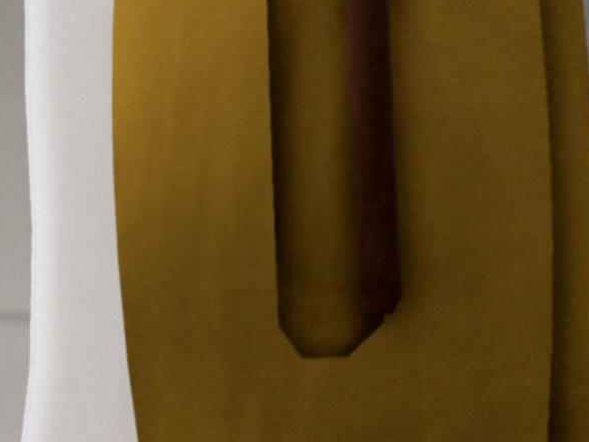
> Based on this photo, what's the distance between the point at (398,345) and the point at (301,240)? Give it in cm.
1.1cm or so.
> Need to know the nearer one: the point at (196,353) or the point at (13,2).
The point at (196,353), by the look of it.
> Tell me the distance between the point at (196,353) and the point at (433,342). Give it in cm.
Best guess: 1.8cm.
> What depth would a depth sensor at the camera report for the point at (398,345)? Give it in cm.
Roughly 9.8cm.
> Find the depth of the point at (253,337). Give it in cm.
It's roughly 9.8cm from the lens.
